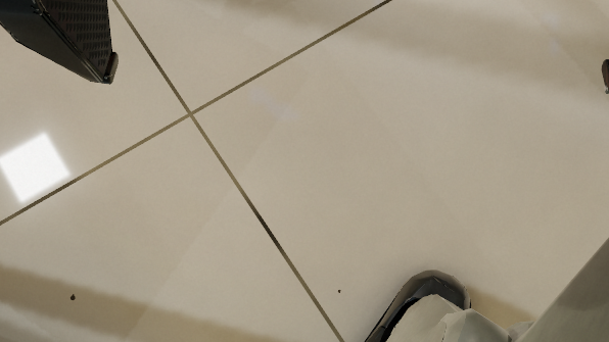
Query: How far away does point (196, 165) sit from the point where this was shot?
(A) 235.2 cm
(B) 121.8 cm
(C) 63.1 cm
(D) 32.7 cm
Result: C
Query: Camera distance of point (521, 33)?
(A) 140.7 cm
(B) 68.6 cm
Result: B
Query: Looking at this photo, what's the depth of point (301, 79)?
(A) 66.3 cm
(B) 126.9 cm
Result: A
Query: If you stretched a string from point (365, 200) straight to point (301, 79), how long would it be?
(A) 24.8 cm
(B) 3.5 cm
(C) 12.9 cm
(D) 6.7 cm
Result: C
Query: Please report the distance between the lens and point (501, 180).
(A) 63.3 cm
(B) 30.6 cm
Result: A
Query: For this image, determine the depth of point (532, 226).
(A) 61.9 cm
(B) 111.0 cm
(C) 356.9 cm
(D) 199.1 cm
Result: A
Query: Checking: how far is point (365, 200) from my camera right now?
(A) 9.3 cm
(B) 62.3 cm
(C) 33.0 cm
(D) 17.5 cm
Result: B
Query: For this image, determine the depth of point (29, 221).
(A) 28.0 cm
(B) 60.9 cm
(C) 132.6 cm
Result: B
